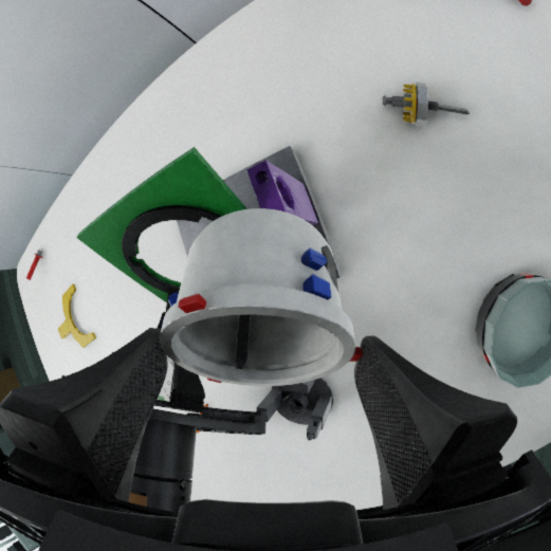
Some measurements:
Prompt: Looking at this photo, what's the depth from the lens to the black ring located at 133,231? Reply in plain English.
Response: The depth is 17.5 centimetres.

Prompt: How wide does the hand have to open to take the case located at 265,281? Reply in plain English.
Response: My estimate is 6.9 centimetres.

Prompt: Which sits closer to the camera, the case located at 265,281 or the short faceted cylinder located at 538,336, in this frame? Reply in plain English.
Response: The closer one is the case.

